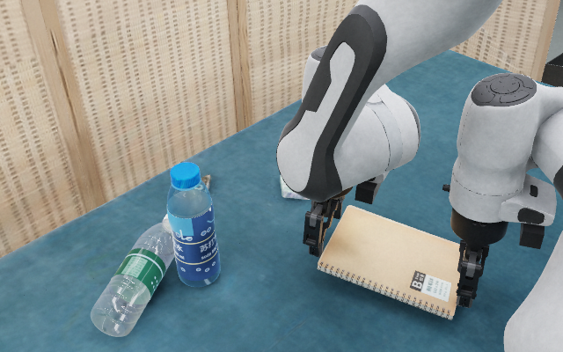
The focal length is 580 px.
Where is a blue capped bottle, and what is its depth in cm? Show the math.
Pixel: (182, 211)
Edge pixels: (172, 237), (215, 229)
Apparent size = sqrt((215 - 172)^2 + (237 - 229)^2) = 44 px
True size: about 6.4 cm
Depth = focal length * true size / apparent size = 580 * 6.4 / 44 = 84.4 cm
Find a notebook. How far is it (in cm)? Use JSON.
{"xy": [376, 245], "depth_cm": 92.3}
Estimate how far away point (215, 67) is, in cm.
148.6
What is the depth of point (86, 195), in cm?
136.0
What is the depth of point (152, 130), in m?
1.423
